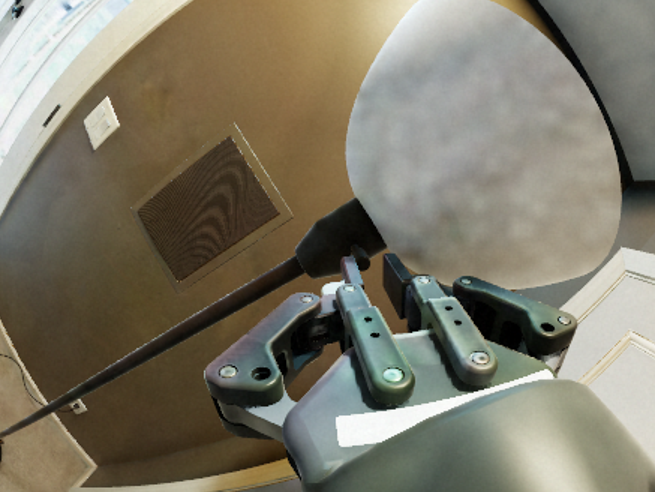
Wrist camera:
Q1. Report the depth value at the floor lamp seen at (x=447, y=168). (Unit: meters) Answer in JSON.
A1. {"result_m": 0.138}

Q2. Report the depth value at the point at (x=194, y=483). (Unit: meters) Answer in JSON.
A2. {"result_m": 0.585}

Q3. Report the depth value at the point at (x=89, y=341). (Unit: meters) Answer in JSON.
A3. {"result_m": 0.758}

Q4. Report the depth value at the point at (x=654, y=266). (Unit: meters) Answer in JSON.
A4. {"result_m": 0.341}

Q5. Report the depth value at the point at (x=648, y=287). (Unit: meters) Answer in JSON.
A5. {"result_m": 0.334}

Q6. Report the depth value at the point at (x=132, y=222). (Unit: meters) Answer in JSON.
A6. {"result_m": 0.688}

